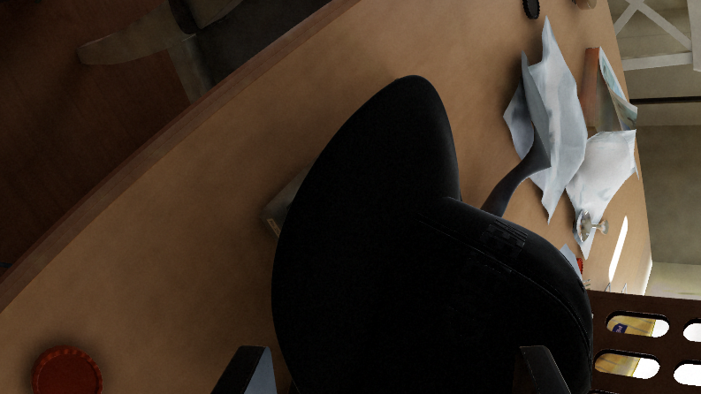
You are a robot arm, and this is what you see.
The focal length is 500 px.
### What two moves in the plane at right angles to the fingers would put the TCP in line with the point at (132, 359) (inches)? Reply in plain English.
4.8 in left and 2.2 in down in the gripper's own frame.

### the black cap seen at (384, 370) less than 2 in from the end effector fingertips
no

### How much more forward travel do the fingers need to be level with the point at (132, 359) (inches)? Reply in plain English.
That'd be 3.1 in.

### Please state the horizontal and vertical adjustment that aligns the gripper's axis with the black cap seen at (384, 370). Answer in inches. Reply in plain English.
The sideways and vertical offset from the gripper's axis to the black cap seen at (384, 370) is 0.3 in left and 2.6 in down.

